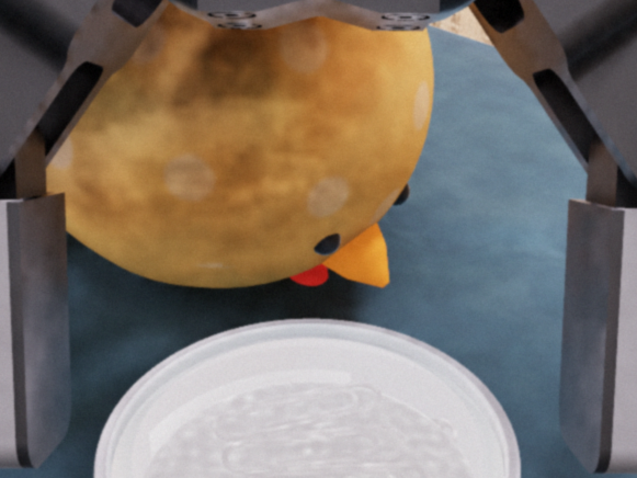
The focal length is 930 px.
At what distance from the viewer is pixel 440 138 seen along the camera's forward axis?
0.307 m

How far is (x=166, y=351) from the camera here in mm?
210

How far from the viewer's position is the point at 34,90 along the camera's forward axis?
0.392ft

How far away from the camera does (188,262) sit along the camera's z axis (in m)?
0.192

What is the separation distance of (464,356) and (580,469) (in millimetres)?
39

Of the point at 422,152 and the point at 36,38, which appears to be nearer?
the point at 36,38

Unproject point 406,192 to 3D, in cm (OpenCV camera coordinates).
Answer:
(2.0, -1.1, 21.2)

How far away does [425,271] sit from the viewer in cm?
23.9

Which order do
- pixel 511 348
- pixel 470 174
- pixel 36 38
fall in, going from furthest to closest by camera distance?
pixel 470 174, pixel 511 348, pixel 36 38

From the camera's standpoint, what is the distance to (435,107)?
32.9cm

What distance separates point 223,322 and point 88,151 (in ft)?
0.191

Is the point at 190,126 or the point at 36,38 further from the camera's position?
the point at 190,126

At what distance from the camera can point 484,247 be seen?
0.816 feet

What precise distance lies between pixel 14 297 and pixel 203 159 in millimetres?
58

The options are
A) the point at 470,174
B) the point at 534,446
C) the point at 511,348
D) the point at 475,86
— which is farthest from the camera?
the point at 475,86

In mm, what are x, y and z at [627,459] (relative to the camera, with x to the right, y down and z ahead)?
(42, 30, 126)

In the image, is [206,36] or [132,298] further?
[132,298]

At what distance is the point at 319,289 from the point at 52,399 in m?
0.103

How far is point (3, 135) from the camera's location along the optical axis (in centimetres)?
12.0

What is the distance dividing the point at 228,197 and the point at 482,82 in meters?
0.195

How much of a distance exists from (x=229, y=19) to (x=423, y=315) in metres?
0.112

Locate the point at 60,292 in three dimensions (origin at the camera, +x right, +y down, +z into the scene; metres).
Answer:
(-0.039, 0.008, 0.142)

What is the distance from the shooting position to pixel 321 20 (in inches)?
6.88
